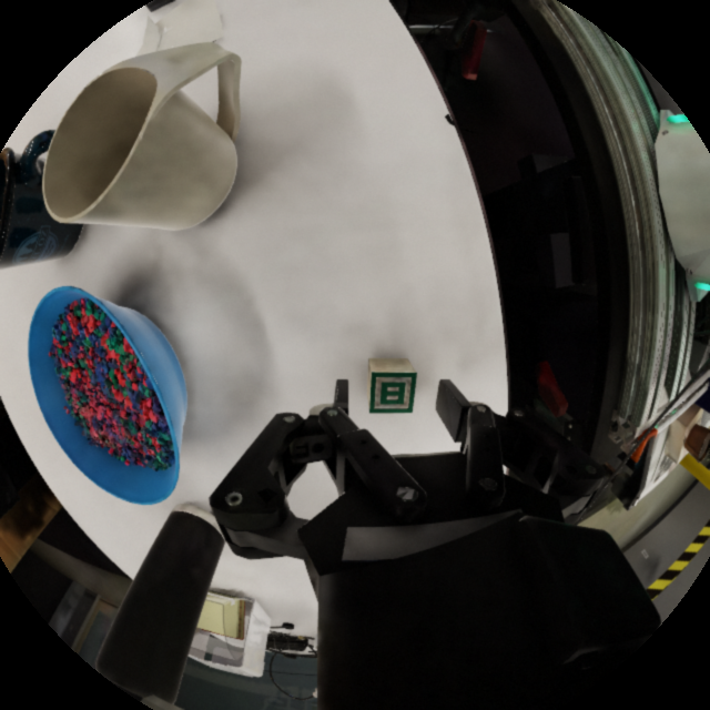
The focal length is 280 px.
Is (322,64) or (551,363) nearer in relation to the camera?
(322,64)

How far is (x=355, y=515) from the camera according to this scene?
0.070 metres

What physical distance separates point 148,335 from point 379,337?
157 mm

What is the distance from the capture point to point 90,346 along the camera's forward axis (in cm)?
14.3

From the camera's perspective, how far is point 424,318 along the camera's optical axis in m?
0.187

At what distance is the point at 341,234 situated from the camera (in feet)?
0.552

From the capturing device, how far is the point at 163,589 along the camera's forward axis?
0.140 metres

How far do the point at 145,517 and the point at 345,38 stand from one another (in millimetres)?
553

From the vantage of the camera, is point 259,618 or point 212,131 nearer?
point 212,131

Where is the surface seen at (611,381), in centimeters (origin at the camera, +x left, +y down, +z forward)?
(-25.5, 2.6, 19.6)

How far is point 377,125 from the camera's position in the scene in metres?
0.144

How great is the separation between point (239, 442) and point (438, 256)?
21.1cm

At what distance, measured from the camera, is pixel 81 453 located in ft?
0.523

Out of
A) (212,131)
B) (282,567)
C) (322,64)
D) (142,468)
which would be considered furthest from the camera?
(282,567)

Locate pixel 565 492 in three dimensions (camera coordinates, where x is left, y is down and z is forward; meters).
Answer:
(-0.075, 0.049, 0.072)

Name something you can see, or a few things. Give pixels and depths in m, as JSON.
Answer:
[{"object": "beige mug", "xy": [104, 174], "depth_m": 0.096}, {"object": "loose pebble clumps", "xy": [70, 347], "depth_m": 0.142}, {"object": "letter cube block", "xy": [398, 386], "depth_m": 0.171}, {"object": "plastic box", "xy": [246, 620], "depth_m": 0.276}]

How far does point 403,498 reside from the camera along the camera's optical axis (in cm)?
6.8

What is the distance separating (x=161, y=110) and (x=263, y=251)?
0.375 ft
